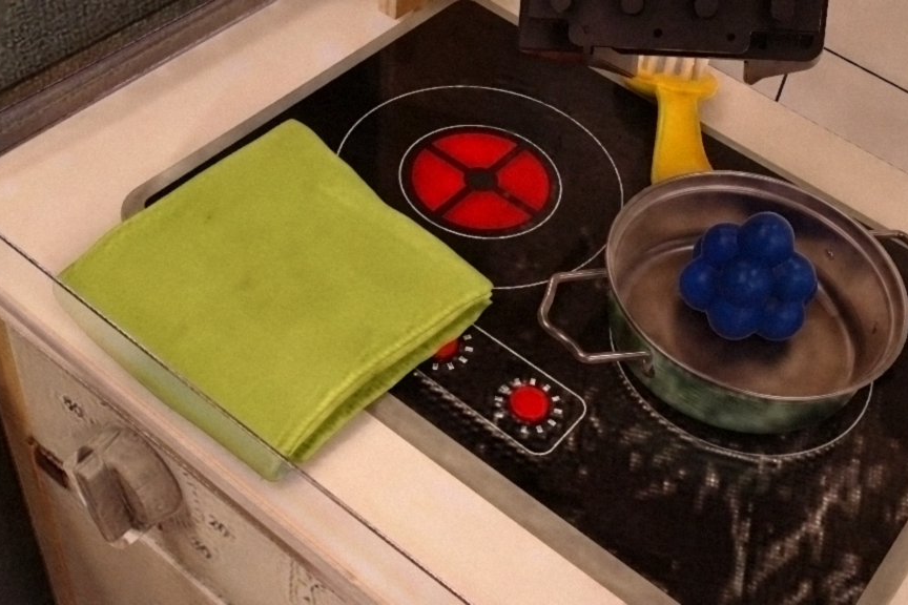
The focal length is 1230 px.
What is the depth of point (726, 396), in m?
0.37
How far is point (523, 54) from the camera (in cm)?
50.7
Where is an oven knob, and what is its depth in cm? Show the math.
Position in the image: (121, 470)
Opposite edges: (91, 438), (152, 527)
Span in pixels = sqrt((152 - 91)^2 + (527 - 438)^2) = 108 px
Physical span: about 3.7 cm
Depth = focal length * physical span / span in pixels = 1230 * 3.7 / 108 = 42.1 cm
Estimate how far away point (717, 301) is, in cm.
40.6
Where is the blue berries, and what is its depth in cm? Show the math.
Position in the image: (761, 256)
Opposite edges: (706, 231), (801, 326)
Span in pixels = sqrt((801 - 706)^2 + (326 - 231)^2) = 134 px
Physical span: about 4.4 cm
Depth = focal length * physical span / span in pixels = 1230 * 4.4 / 134 = 40.4 cm
